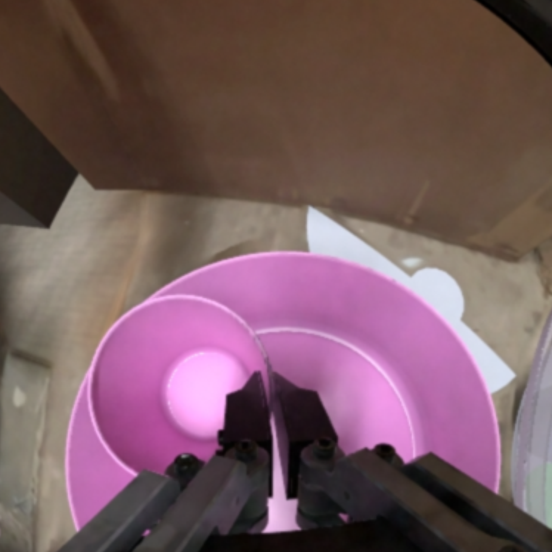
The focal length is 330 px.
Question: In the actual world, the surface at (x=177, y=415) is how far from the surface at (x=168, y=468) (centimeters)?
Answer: 13.2 centimeters

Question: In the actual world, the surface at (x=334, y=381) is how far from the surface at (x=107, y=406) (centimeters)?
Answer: 15.6 centimeters

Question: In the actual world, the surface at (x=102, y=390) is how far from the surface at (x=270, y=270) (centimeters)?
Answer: 11.3 centimeters

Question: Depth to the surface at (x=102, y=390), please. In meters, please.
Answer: 0.124 meters

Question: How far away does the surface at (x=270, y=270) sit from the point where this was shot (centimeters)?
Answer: 19.3 centimeters

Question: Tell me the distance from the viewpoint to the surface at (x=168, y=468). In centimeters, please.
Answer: 5.7 centimeters

